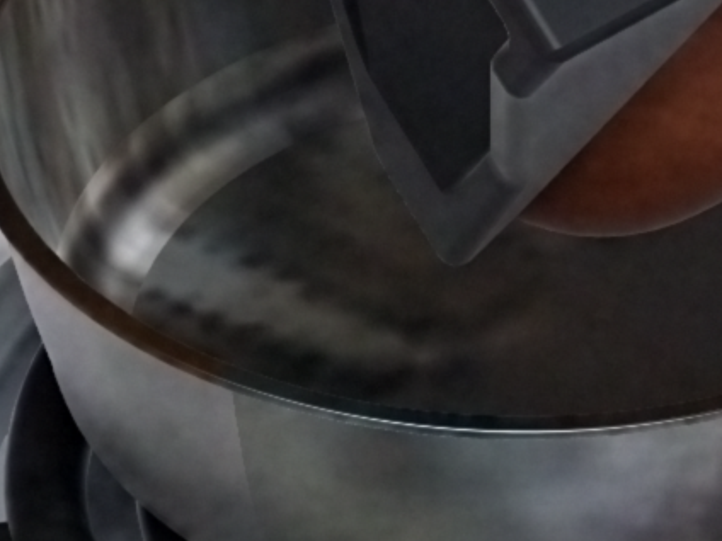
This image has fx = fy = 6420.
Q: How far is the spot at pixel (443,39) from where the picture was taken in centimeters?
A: 50.5
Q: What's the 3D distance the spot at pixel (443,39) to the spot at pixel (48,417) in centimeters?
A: 7.3
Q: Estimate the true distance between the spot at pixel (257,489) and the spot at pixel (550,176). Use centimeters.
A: 3.9
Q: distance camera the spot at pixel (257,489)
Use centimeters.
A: 52.5
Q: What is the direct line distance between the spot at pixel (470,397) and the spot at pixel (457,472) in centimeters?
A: 4.5
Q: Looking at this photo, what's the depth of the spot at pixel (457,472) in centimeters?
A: 51.4
